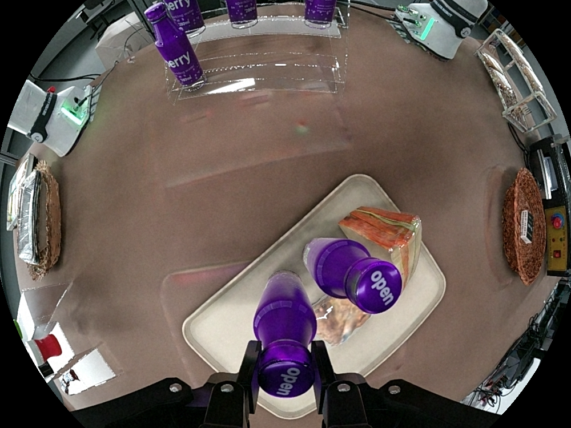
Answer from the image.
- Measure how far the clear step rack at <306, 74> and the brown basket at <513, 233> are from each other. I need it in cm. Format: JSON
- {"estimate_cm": 54.5}
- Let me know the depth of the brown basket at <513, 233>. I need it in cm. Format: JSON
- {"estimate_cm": 23.3}
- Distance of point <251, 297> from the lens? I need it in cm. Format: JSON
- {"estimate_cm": 26.6}
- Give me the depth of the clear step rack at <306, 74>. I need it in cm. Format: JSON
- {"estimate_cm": 30.6}
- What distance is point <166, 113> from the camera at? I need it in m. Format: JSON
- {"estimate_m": 0.303}
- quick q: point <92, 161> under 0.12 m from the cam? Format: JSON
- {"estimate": false}
